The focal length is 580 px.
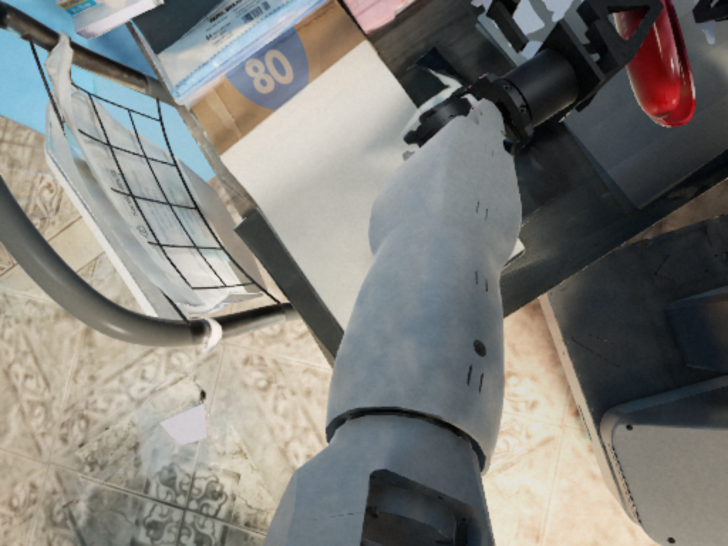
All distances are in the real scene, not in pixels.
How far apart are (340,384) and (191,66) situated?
506mm

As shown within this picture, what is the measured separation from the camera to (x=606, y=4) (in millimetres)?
506

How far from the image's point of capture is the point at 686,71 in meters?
0.611

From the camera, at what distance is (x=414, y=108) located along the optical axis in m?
0.676

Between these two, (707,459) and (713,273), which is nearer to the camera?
(707,459)

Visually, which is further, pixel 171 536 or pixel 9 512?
pixel 9 512

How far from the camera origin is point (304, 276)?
0.687 m

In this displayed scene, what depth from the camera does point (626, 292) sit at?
1.076 m

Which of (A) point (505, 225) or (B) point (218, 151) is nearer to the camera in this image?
(A) point (505, 225)

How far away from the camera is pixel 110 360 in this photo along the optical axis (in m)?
1.584

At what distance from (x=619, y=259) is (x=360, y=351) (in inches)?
35.54

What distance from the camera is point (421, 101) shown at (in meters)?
0.682

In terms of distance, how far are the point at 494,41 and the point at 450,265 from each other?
0.423m

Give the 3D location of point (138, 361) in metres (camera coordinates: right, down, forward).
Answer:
(-0.612, 0.241, 1.565)

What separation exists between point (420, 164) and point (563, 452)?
42.31 inches

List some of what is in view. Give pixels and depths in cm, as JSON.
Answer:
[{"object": "flat rectangular package", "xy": [268, 39], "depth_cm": 68.5}, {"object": "red oval case", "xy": [654, 81], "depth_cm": 53.8}]

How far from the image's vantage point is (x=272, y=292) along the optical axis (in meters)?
1.503

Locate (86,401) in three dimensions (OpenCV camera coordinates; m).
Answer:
(-0.766, 0.355, 1.587)
